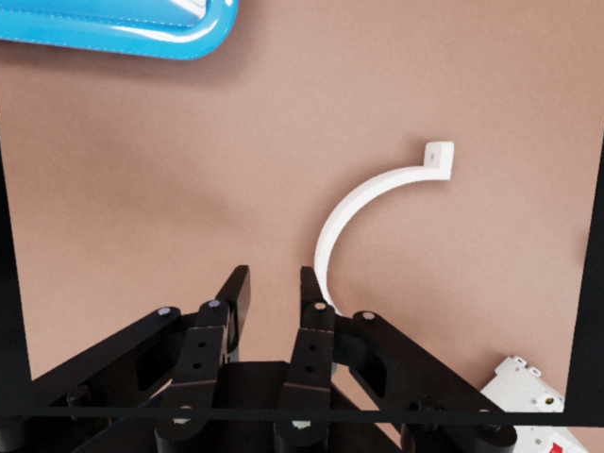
How far does the white curved bracket at (332, 226) lie from the point of view of this shot?
22 centimeters
Please report the distance between the lens and the spot at pixel (494, 427).
7 centimeters
Of the two, the spot at pixel (332, 230) and the spot at pixel (536, 370), which one is farther back?
The spot at pixel (536, 370)
How far does the spot at pixel (432, 375) sit from the white curved bracket at (332, 226)?
14 centimeters
